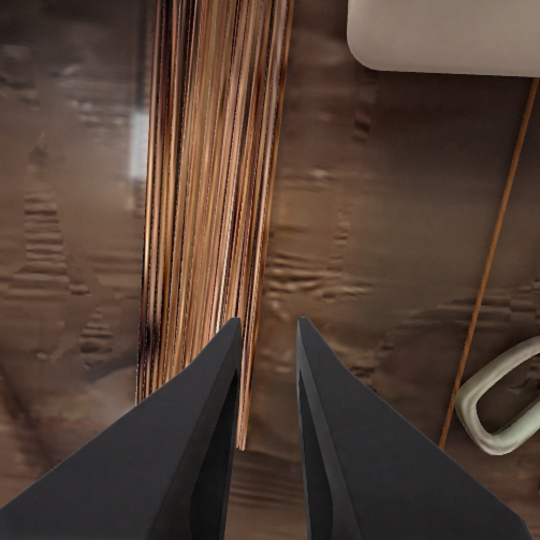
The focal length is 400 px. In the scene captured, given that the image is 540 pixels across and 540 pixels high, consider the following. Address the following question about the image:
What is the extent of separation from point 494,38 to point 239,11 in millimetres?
99

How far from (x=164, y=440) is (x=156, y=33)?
174mm

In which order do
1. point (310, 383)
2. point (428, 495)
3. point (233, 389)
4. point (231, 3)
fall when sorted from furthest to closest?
point (231, 3)
point (233, 389)
point (310, 383)
point (428, 495)

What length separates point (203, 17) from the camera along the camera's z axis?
16.9 centimetres

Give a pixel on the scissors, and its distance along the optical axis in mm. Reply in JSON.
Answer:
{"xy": [535, 414], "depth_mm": 185}

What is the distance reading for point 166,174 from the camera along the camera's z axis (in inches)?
7.05

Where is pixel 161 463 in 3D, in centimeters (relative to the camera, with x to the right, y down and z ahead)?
(-1.5, 2.6, 5.3)

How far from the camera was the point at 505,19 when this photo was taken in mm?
114

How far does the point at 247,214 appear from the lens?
0.181m

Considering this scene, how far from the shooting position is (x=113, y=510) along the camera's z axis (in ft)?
0.149

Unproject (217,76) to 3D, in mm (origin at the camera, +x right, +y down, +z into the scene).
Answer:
(-22, -82, 170)

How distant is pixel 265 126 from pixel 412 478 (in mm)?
154

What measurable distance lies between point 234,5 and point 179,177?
0.241 ft

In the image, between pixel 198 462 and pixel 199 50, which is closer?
pixel 198 462

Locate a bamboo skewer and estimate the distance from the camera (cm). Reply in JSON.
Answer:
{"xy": [216, 146], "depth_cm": 17.0}

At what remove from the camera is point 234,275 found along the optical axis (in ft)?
0.586

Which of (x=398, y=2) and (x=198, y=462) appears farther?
(x=398, y=2)

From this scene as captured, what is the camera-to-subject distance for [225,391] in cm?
8.8

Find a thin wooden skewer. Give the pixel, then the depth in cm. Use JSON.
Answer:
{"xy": [521, 137], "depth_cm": 17.7}

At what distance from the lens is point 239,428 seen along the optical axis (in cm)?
19.2
